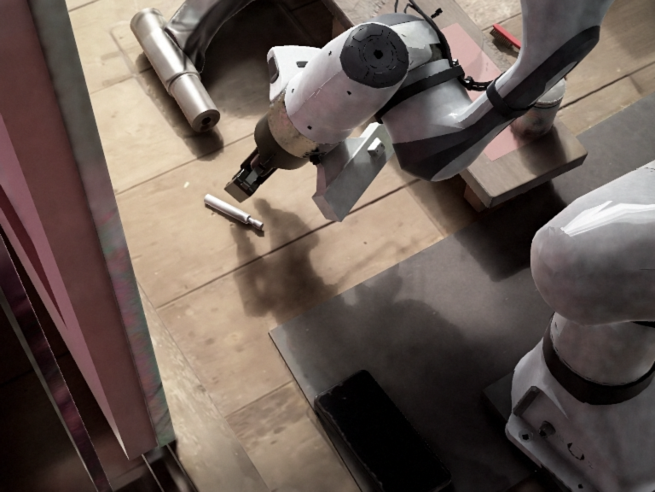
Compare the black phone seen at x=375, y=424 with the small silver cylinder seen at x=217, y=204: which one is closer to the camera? Between the black phone seen at x=375, y=424 and the small silver cylinder seen at x=217, y=204, the one closer to the camera is the black phone.
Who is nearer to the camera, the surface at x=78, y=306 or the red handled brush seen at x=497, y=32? Weighing the surface at x=78, y=306 against the red handled brush seen at x=497, y=32 for camera distance, the nearer is the surface at x=78, y=306.
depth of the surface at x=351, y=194 The distance between the lens and the surface at x=351, y=194 is 1.16 m.
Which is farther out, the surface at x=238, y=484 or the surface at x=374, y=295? Of the surface at x=238, y=484 and the surface at x=374, y=295, the camera is farther from the surface at x=374, y=295.
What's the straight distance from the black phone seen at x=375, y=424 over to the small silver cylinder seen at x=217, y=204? Measured point to point, the black phone seen at x=375, y=424 and the small silver cylinder seen at x=217, y=204 are 0.36 m apart.
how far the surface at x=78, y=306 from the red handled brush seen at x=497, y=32 The real-world distance between the surface at x=78, y=306 and the red handled brush seen at x=497, y=32 is approximately 0.90 m.
